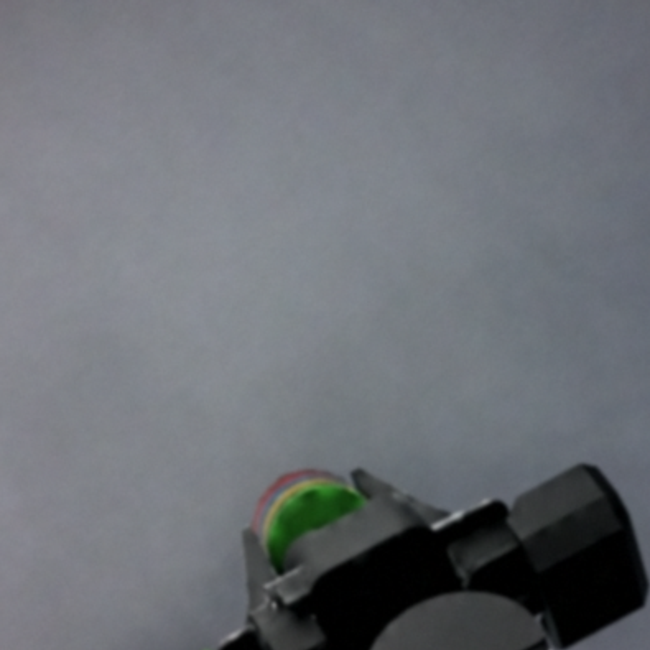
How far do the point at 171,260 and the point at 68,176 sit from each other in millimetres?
56

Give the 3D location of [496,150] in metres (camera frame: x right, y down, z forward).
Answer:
(0.071, -0.072, 1.200)

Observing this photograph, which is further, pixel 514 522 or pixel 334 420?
pixel 334 420

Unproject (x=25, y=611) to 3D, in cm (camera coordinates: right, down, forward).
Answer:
(-11.9, 11.4, 114.7)

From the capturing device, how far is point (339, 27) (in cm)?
121.3

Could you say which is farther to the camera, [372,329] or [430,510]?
[372,329]

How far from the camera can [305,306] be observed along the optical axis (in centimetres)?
118.1

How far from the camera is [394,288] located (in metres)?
1.184

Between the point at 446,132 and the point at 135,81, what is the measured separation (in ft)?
0.430

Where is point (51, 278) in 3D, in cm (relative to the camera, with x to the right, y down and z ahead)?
(-11.2, -1.9, 118.2)

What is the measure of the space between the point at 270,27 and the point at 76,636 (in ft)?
0.879

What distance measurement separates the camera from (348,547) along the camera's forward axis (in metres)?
0.936

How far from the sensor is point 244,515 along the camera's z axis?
1158 mm

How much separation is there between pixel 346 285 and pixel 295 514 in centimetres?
16.2

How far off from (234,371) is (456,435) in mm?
94

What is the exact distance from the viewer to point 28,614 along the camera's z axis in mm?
1147

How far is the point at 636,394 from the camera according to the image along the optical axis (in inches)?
46.24

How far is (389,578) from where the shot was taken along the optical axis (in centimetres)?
93.5

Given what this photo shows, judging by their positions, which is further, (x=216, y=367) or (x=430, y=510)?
(x=216, y=367)

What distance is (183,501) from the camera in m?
1.160

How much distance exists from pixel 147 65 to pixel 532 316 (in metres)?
0.192
